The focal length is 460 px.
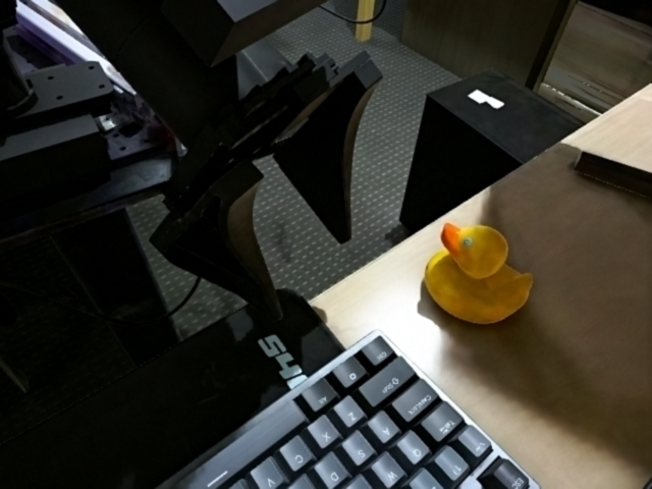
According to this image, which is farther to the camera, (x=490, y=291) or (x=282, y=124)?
(x=490, y=291)

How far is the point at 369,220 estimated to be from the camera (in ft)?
4.772

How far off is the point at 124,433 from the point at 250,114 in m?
0.214

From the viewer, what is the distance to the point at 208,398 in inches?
11.95

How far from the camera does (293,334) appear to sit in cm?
33.5

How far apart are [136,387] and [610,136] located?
521 millimetres

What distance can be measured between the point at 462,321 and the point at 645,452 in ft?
0.446

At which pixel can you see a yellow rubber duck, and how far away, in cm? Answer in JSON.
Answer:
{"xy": [479, 283], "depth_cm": 34.1}

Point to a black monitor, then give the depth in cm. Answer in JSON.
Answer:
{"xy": [644, 186], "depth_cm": 43.5}

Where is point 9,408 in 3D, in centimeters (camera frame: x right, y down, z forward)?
(-71.6, 37.0, 105.3)

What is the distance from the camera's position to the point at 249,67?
232mm

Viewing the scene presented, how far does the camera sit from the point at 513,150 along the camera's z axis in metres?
0.971

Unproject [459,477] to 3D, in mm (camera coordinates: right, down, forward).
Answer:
(71, 123, 245)

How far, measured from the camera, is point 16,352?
44.79 inches

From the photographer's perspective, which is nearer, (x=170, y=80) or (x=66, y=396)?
(x=170, y=80)

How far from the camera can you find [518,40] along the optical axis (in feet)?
5.629

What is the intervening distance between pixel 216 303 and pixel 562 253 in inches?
39.16

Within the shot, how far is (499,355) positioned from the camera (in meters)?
0.333

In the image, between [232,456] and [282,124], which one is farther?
[232,456]
